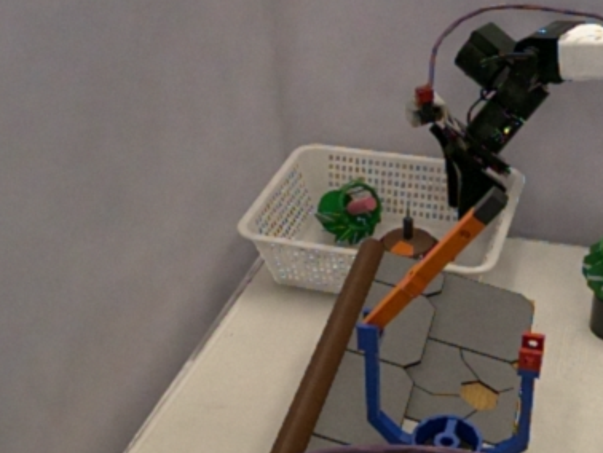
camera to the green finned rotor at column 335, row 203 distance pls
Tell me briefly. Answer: Looks like 1.43m.
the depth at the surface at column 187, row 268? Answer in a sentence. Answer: Its depth is about 1.28m.
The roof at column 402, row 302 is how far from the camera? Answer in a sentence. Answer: It's roughly 0.77m from the lens.
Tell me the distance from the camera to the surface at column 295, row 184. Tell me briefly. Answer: Depth: 1.43m.
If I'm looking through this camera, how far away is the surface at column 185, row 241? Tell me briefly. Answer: 1.26m, roughly.
